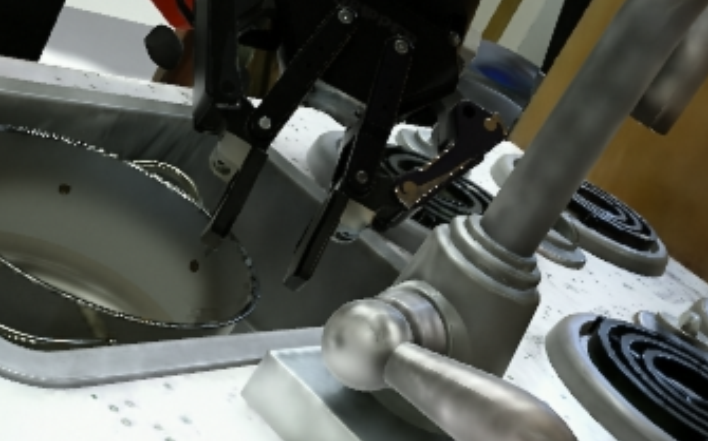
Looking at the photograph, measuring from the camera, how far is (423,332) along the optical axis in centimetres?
30.7

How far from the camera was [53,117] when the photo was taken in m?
0.464

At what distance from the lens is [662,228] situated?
794 millimetres

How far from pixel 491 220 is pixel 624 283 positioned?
1.189 ft

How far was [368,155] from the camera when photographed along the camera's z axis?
416 millimetres

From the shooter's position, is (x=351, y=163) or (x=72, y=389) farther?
(x=351, y=163)

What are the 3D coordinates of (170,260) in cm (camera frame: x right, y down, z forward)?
(-7.8, 1.7, 46.1)

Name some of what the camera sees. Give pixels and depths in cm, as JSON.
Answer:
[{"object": "hob knob", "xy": [681, 328], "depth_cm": 58.7}, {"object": "tap lever", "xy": [411, 363], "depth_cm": 29.1}]

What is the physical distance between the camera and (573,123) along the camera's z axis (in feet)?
1.017

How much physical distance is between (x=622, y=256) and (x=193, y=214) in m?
0.333

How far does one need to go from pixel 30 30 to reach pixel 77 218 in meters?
0.360

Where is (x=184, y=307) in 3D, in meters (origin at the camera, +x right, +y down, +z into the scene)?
(-0.070, 0.036, 0.455)

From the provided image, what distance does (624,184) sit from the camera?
812 millimetres

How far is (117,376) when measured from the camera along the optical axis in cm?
30.3

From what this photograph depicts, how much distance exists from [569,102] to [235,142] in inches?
5.60

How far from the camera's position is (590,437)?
17.16 inches

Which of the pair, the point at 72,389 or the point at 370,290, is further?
the point at 370,290

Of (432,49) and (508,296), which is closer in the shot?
(508,296)
